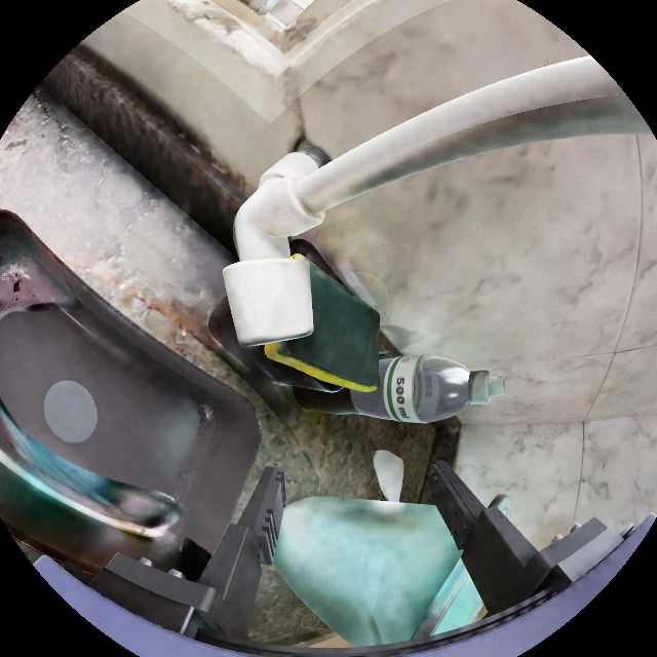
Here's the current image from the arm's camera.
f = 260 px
Q1. The white tap at column 487, row 129 — depth?
A: 9 cm B: 4 cm C: 20 cm
A1. B

Q2. The point at column 148, row 373 — depth?
A: 19 cm B: 30 cm C: 12 cm D: 7 cm
A2. B

Q3. The white pipe fitting at column 266, row 288 — depth?
A: 21 cm B: 11 cm
A3. B

Q4. The point at column 166, row 178 — depth?
A: 21 cm B: 110 cm C: 36 cm D: 63 cm
A4. A

